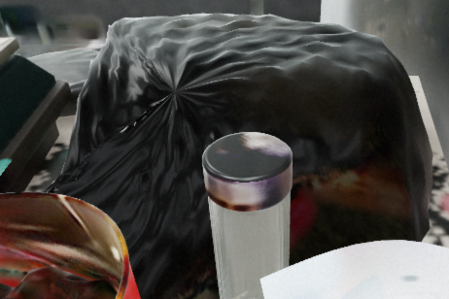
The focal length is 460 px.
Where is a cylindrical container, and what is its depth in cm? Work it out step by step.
Location: (258, 242)
Edge pixels: (212, 242), (289, 242)
Apparent span = 289 - 212 = 77 px
Actual span ≈ 5.8 cm
Distance = focal length × actual span / apparent span = 460 × 5.8 / 77 = 34.6 cm
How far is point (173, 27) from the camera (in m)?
0.66
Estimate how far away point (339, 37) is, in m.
0.62
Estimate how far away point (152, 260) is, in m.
0.44
